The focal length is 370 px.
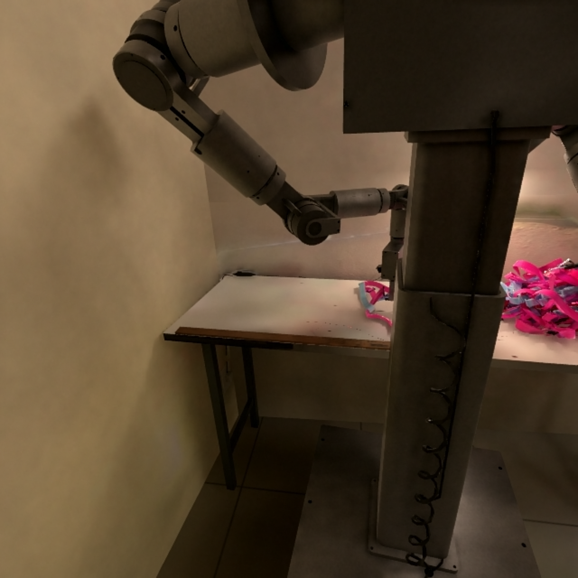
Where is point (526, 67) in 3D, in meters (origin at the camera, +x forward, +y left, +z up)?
(0.398, -0.257, 0.240)

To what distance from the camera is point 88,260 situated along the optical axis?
0.813m

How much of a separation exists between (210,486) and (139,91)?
1.381 m

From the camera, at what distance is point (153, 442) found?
1099 mm

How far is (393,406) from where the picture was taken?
64.9cm

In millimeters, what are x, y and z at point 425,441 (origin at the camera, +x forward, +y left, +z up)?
(660, -246, -274)

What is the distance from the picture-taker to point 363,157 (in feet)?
4.000

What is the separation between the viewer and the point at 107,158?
0.849m

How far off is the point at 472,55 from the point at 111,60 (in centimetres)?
79.9

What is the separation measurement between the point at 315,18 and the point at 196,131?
30.2 cm

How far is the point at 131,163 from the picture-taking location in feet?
3.052

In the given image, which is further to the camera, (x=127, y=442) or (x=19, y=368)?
(x=127, y=442)

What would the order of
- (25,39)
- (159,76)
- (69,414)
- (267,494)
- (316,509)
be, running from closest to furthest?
(159,76) < (25,39) < (69,414) < (316,509) < (267,494)

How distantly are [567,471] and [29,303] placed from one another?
186.4cm

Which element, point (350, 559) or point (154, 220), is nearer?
point (350, 559)

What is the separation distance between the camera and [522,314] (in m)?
1.029

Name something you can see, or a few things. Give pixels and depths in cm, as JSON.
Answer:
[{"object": "wooden ruler", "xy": [362, 343], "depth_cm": 97.3}]

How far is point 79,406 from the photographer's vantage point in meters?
0.817
